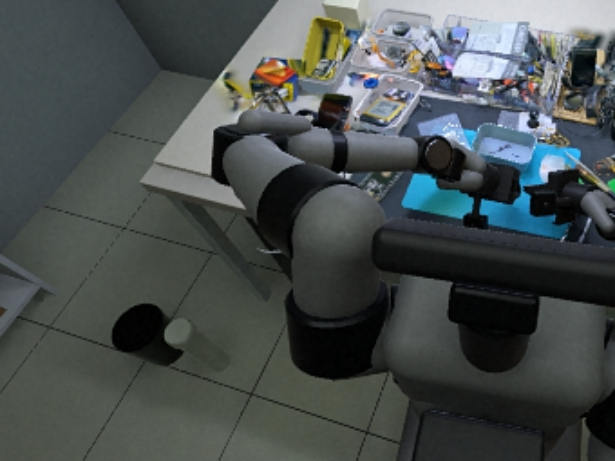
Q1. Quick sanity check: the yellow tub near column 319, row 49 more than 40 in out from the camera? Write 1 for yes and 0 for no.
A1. 1

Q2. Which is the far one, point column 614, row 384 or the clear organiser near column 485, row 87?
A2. the clear organiser near column 485, row 87

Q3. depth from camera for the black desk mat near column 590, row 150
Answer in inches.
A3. about 41.2 in

